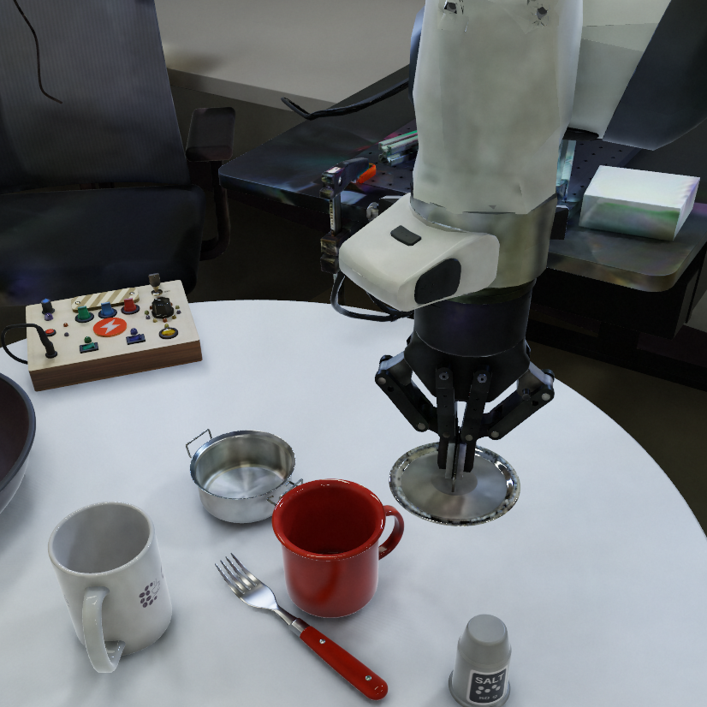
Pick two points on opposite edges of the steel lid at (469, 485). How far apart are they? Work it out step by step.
Actual size: about 10.0 cm
Opposite edges: (388, 479), (520, 490)
Size in the image = sqrt((520 - 388)^2 + (490 - 479)^2) = 132 px
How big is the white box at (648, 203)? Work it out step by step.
Actual size: about 12.7 cm
Opposite edges: (584, 193), (691, 210)
Size in the image = sqrt((691 - 584)^2 + (210 - 193)^2) = 108 px
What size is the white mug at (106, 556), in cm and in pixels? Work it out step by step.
Actual size: about 12.4 cm
Opposite edges: (88, 505), (140, 650)
Size in the image = sqrt((140 - 88)^2 + (650 - 505)^2) = 154 px
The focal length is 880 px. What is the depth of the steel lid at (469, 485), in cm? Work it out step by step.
Distance from the camera = focal length * actual size / size in the image = 880 * 10.0 / 132 = 66.7 cm
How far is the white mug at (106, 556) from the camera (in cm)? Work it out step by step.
Distance from the camera = focal length * actual size / size in the image = 880 * 12.4 / 154 = 70.9 cm
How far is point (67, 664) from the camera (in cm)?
70.8
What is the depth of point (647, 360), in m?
2.152
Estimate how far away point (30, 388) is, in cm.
100.7
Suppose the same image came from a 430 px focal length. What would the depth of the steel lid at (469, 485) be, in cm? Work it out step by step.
Distance from the camera = focal length * actual size / size in the image = 430 * 10.0 / 132 = 32.6 cm
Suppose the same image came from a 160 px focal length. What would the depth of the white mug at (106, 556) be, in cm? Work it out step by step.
Distance from the camera = focal length * actual size / size in the image = 160 * 12.4 / 154 = 12.9 cm
